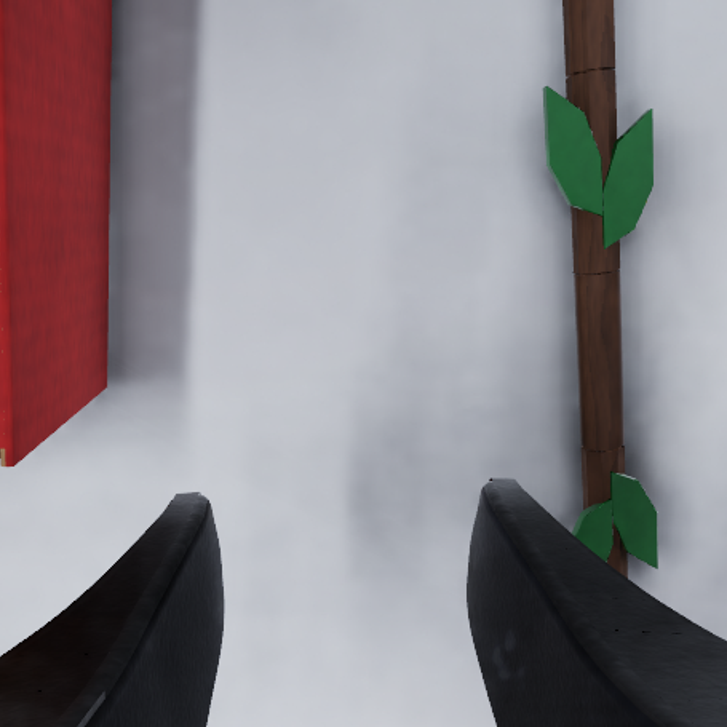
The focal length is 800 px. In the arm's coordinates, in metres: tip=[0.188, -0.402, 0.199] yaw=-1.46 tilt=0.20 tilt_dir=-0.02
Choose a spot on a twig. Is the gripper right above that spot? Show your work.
Twig: at (604, 210)
Going straight down, the gripper lands at: (330, 393)
Offset right in the picture ≈ 0.072 m
Offset up in the picture ≈ 0.046 m
Picture right, in the arm's axes = (cos(yaw), sin(yaw)) = (cos(-1.46), sin(-1.46)) = (0.111, -0.994)
Picture up, in the arm's axes = (-sin(yaw), cos(yaw)) = (0.994, 0.111)
Move = offset right · picture right + offset up · picture up = 0.072 · (0.111, -0.994) + 0.046 · (0.994, 0.111) = (0.054, -0.066) m
Goal = tip + move = (0.188, -0.402) + (0.054, -0.066) = (0.242, -0.468) m
Length of the move = √(0.054² + (-0.066)²) = 0.085 m
Lined up (within 0.02 m)? 0.085 ≥ 0.02, so no
